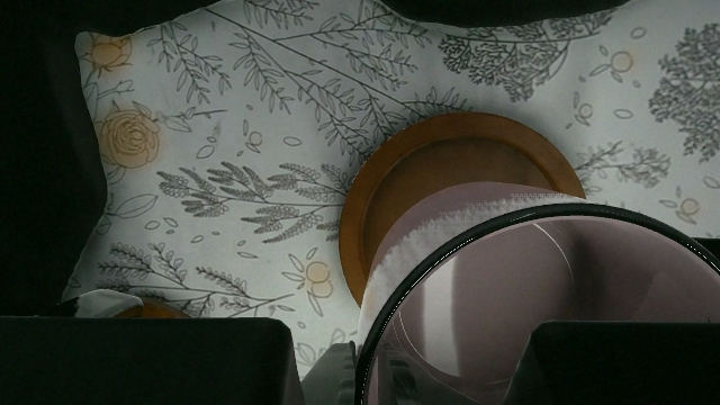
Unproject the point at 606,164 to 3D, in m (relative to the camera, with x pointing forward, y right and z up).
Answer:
(0.262, 0.110, 0.017)

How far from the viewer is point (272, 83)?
10.19 inches

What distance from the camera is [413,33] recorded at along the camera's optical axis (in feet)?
0.837

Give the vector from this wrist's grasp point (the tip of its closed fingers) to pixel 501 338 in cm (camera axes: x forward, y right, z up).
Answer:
(6.7, 4.7, -1.6)

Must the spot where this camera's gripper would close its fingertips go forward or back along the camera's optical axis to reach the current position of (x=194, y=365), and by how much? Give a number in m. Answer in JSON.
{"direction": "back", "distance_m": 0.109}

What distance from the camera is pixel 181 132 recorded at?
26.2cm

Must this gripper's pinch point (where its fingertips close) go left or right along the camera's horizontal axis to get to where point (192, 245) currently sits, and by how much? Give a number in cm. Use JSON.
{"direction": "left", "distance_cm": 7.9}

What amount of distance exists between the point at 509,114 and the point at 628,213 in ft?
0.488

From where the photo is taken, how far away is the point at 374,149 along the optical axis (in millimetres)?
262

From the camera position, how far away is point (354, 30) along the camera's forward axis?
0.255 metres

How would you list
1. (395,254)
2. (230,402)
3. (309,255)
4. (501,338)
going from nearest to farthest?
1. (230,402)
2. (395,254)
3. (501,338)
4. (309,255)

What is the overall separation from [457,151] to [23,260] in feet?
0.621

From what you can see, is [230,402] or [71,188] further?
[71,188]

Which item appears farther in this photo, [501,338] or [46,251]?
[46,251]

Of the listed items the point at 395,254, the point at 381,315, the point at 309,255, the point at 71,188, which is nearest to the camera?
the point at 381,315

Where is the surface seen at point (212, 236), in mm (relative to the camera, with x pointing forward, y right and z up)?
(268, -68, -16)

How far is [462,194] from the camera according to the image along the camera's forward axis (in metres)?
0.165

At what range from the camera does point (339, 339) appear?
274 millimetres

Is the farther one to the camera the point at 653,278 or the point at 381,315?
the point at 653,278

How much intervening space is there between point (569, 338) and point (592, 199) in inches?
9.92

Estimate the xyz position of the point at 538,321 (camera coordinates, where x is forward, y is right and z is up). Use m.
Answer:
(0.203, 0.062, -0.041)

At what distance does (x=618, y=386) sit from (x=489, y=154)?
23.6 cm

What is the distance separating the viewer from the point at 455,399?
0.088 meters

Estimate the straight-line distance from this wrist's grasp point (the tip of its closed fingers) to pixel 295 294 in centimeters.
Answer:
13.9

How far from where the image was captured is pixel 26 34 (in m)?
0.236

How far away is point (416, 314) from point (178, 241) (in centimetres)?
12.5

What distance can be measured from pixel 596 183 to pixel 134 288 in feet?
0.712
